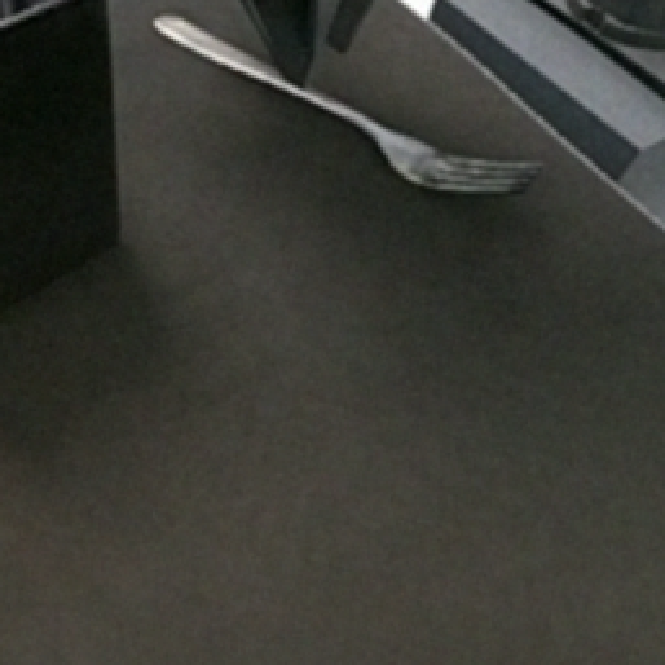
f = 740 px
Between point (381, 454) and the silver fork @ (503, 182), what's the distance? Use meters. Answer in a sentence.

I get 0.126 metres.

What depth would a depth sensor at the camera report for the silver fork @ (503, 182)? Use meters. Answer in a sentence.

I'd say 0.325 metres.

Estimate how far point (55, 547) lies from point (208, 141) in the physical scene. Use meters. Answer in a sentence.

They're about 0.188 metres apart.

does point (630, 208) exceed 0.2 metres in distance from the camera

Yes

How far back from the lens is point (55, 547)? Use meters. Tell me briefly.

Close to 0.239 metres.

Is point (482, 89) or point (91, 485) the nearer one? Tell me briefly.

Going with point (91, 485).

